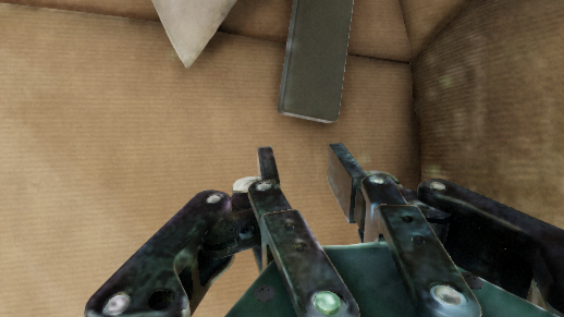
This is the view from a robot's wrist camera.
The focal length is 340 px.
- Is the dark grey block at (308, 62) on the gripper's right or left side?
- Right
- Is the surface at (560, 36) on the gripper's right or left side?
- Right
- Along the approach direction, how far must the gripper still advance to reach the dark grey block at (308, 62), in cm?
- 7.9 centimeters
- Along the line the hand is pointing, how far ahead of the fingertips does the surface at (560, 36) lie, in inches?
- 0.7 inches
